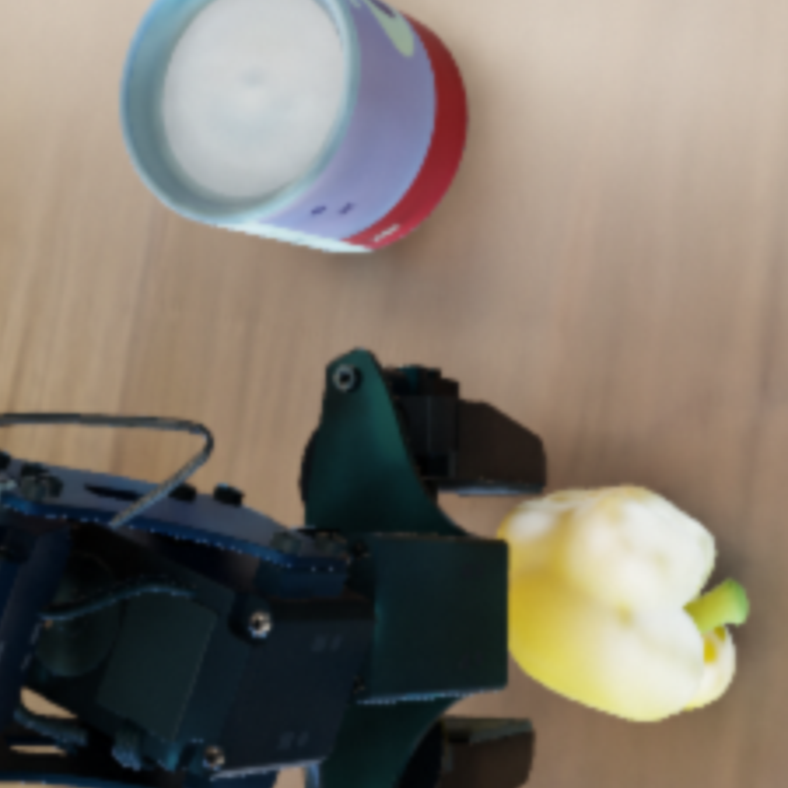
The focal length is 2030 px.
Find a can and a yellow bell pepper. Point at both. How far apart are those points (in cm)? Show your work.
Can: pixel (299, 138), depth ≈ 46.8 cm
Yellow bell pepper: pixel (600, 646), depth ≈ 41.7 cm
Difference in the image plane ≈ 12.8 cm
Depth difference = 46.8 − 41.7 = 5.1 cm
Total distance = √(difference in the image plane² + depth difference²) = √(12.8² + 5.1²) = 13.8 cm
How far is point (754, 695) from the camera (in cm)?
45.2
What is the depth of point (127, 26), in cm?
55.6
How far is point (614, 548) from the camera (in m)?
0.420
